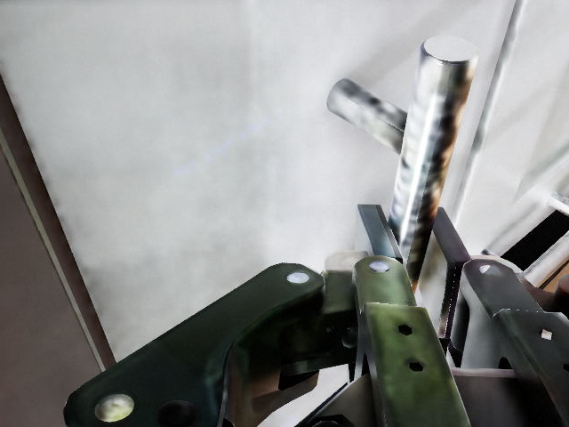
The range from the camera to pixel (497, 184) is 27.0 cm.
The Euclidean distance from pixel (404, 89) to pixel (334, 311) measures 8.1 cm.
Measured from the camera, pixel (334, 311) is 11.7 cm away.
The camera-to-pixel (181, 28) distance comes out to 10.4 cm.
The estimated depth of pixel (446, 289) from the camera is 13.4 cm.
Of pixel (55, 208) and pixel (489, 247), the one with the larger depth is pixel (489, 247).
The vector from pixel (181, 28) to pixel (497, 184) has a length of 20.8 cm.
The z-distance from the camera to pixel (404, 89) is 16.7 cm.
